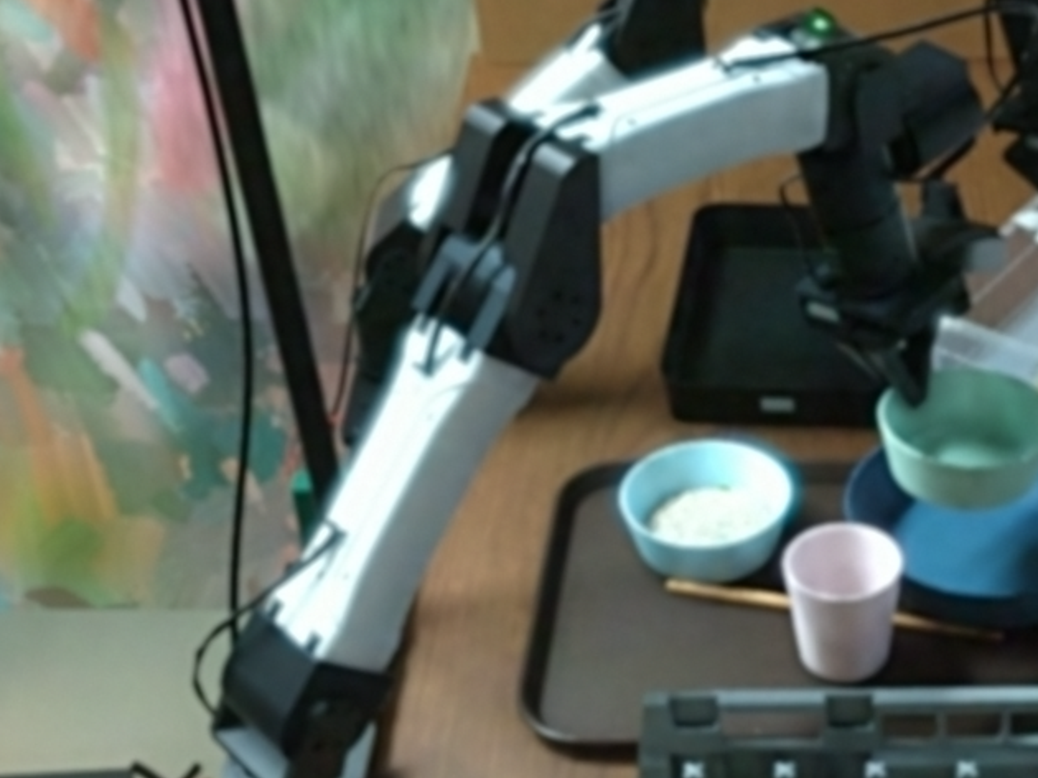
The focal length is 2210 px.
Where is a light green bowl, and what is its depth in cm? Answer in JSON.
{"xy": [958, 440], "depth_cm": 152.0}
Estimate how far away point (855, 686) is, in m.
1.474
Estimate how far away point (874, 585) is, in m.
1.489
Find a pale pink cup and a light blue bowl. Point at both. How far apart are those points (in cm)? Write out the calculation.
Pale pink cup: pixel (827, 569), depth ≈ 148.9 cm
Light blue bowl: pixel (747, 468), depth ≈ 161.1 cm
Offset across the image ≈ 9.1 cm
Depth offset = 161.1 − 148.9 = 12.2 cm
Distance = √(offset across the image² + depth offset²) = √(9.1² + 12.2²) = 15.2 cm
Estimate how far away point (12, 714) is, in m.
2.573
